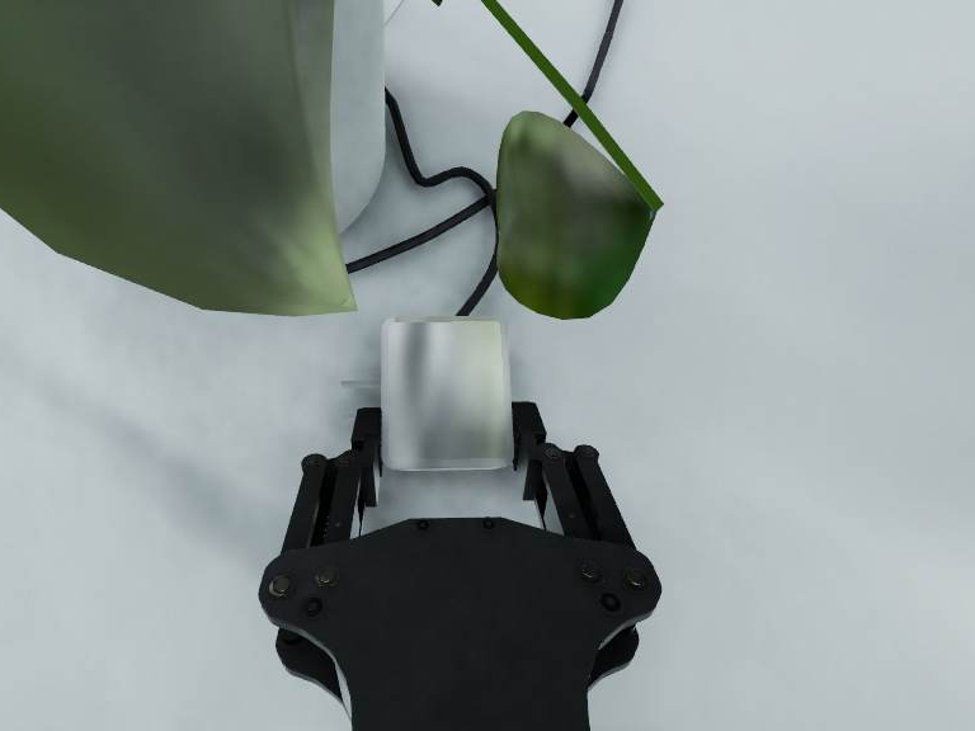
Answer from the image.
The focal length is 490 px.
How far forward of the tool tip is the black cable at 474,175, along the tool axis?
approx. 9.2 centimeters
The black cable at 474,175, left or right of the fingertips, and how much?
right by 1.6 centimeters
